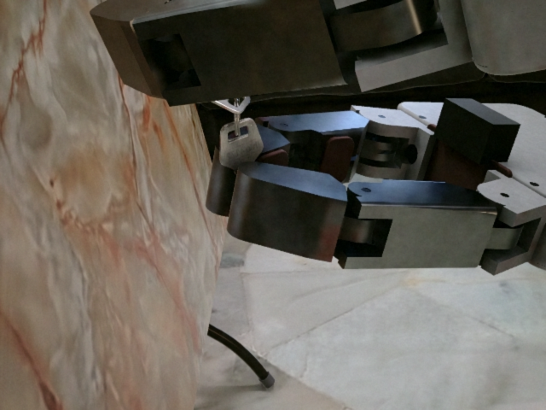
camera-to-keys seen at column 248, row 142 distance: 353 mm
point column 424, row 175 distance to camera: 461 mm
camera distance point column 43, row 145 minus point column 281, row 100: -1284 mm
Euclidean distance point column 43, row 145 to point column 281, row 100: 1326 mm
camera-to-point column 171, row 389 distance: 982 mm
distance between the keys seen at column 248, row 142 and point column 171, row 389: 697 mm
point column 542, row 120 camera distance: 520 mm
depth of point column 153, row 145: 1051 mm
